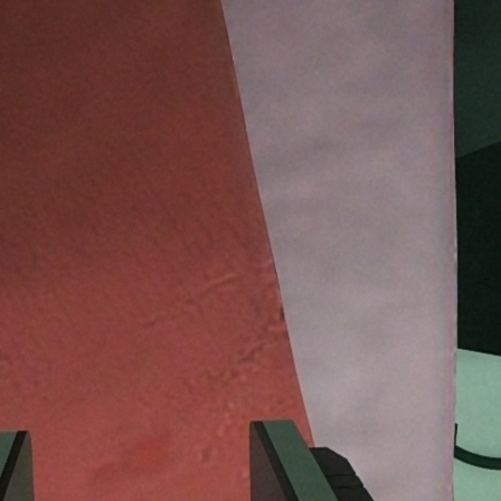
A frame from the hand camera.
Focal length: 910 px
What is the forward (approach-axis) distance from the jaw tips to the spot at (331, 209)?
7.8 in

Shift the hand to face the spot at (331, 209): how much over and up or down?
3.0 in right / 0.8 in up

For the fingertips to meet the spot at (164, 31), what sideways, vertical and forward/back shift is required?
0.3 in right / 3.2 in up / 3.8 in forward

